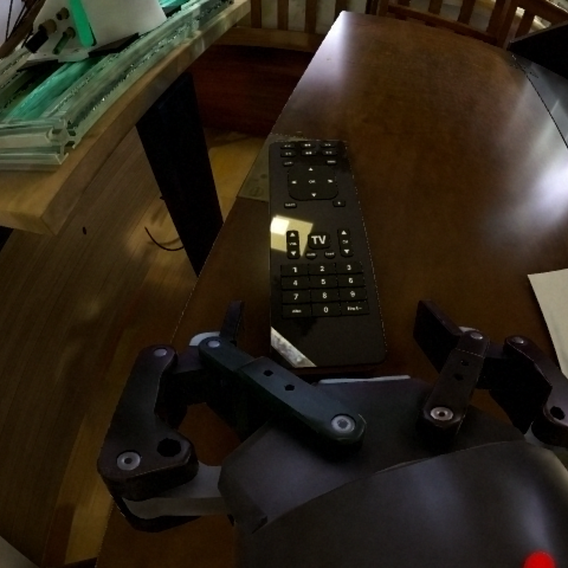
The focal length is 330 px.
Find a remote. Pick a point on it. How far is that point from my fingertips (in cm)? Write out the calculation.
Where the fingertips would meet: pixel (330, 308), depth ~ 17.3 cm
Remote: pixel (326, 289), depth ~ 16.7 cm
Ahead = object depth - fingertip depth = 16.7 - 17.3 = -0.6 cm
Right of the fingertips ~ -0.3 cm
Down from the fingertips ~ -1.0 cm
Straight-line distance = sqrt(ahead**2 + right**2 + down**2) = sqrt((-0.6)**2 + (-0.3)**2 + (-1.0)**2) = 1.2 cm
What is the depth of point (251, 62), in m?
1.24
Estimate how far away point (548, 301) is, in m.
0.18
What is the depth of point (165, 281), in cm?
110.5
